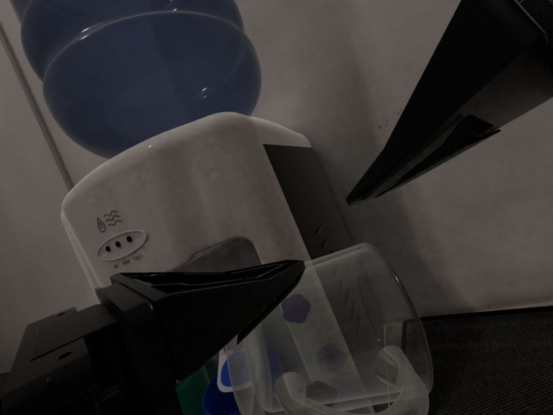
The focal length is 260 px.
How far off is the point at x=411, y=124 from whoever took this picture? Use cm. No need to be exact.
=> 8
I want the one farther from the camera, the black mesh tray seen at x=463, y=376 or the point at x=498, y=187.
=> point at x=498, y=187
How far is the point at x=154, y=146 from me, looking through this camera? Use cm. No need to be exact.
=> 21
Depth to the point at x=296, y=142, please. Use cm. No need to be exact.
=> 34
Estimate how far the black mesh tray seen at x=463, y=376 lies from the point at x=154, y=146 in the physical scene. Use cm. No need to be exact.
=> 40
Is the point at x=42, y=363 more distant from the camera than 9.1 cm? True or false?
=> False
